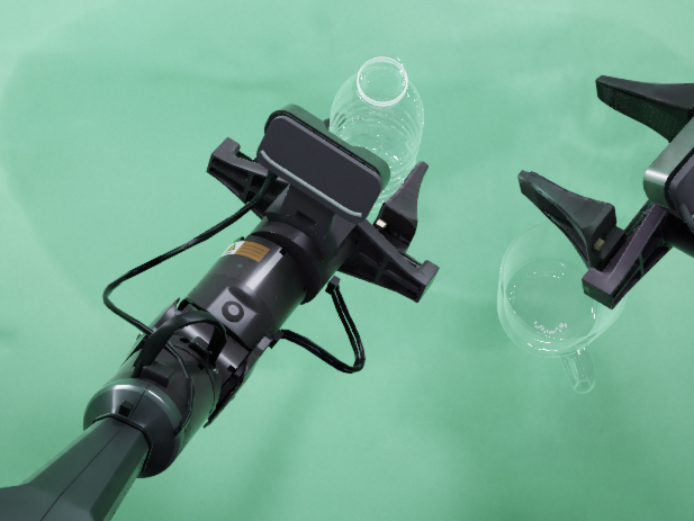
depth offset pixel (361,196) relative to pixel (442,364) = -0.7 ft
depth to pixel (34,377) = 4.0 ft
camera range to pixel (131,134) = 4.2 ft
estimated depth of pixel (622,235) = 3.3 ft
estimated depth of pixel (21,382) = 4.0 ft
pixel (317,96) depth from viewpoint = 4.3 ft
